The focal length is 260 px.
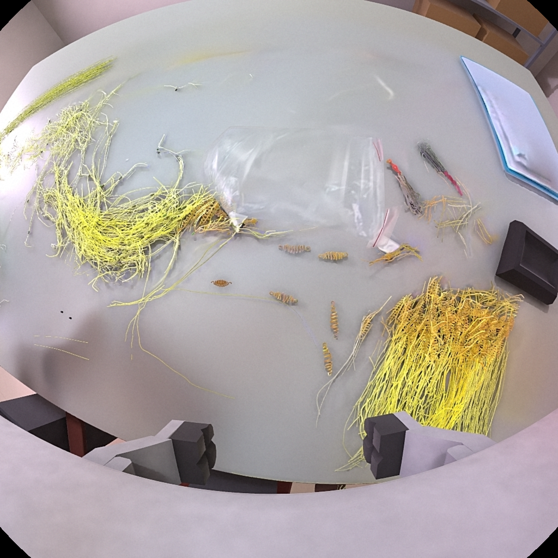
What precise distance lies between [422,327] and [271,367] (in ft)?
0.542

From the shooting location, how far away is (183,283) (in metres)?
0.270

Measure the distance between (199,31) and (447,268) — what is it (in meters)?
0.639

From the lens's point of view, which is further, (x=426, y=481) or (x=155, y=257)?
(x=155, y=257)

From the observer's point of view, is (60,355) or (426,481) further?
(60,355)

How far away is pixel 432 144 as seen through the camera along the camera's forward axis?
0.934 ft

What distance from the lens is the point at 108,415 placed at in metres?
0.250

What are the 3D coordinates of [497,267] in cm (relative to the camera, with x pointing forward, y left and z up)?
(25.7, -29.2, 1.5)

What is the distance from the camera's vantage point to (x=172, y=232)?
279 millimetres

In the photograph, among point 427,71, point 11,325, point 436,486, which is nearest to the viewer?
point 436,486

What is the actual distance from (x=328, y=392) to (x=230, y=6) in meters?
0.806

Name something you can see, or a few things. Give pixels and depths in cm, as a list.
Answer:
- large clear plastic bag [267,185]: 25.4 cm
- white rectangular package [502,97]: 26.9 cm

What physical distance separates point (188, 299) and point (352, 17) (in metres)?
0.660

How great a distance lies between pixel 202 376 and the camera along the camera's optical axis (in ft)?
0.836

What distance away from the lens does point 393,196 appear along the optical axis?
275mm

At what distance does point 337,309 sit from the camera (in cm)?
26.0

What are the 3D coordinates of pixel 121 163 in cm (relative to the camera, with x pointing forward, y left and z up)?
(29.9, 22.9, 16.7)

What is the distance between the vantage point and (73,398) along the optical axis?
0.834ft
